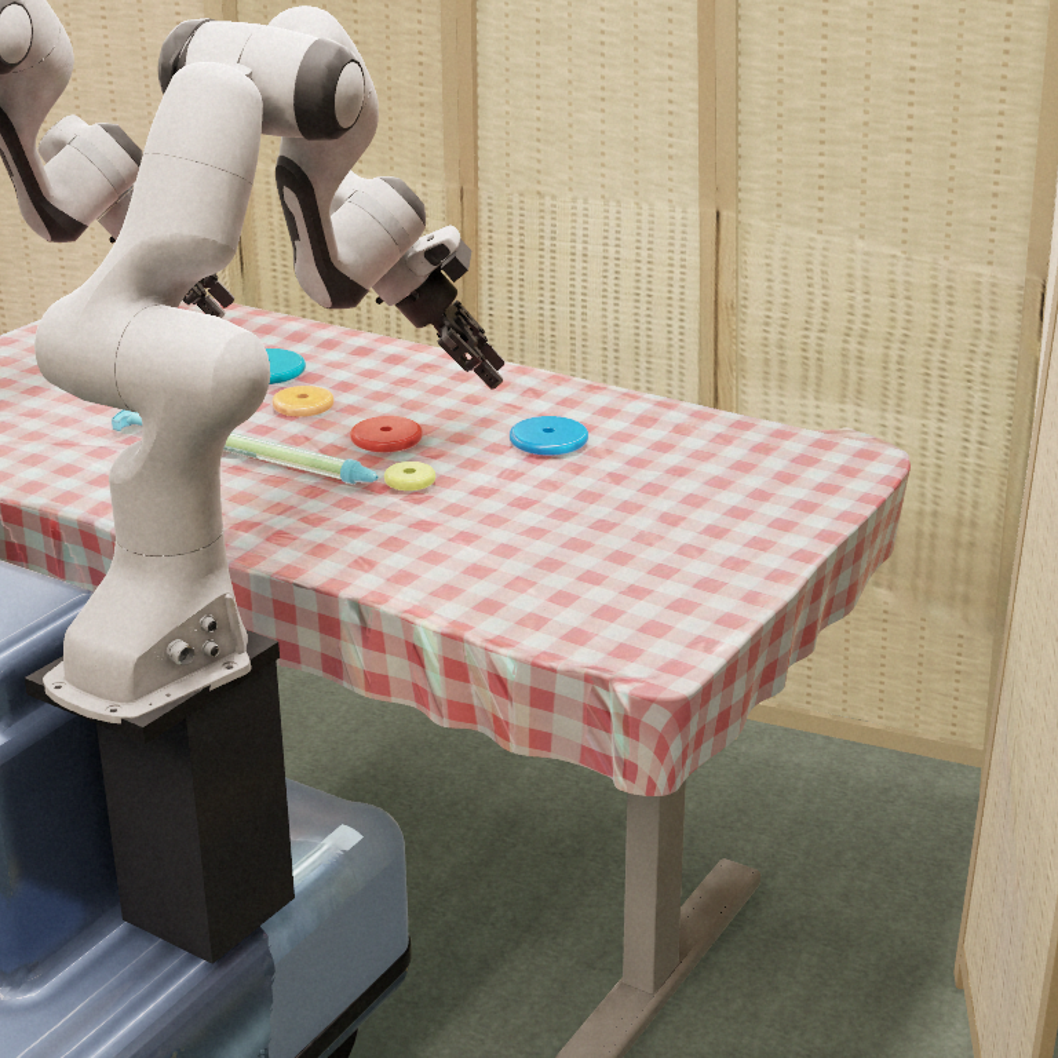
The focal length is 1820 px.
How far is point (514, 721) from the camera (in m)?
2.028
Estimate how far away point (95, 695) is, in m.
1.853
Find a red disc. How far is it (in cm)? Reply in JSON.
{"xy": [408, 430], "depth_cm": 247.5}
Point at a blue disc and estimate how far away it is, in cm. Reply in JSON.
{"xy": [566, 430], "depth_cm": 248.0}
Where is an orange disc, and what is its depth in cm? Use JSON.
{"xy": [317, 404], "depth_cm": 255.3}
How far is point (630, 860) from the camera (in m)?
2.457
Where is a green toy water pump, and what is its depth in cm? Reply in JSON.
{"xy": [243, 448], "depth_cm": 241.0}
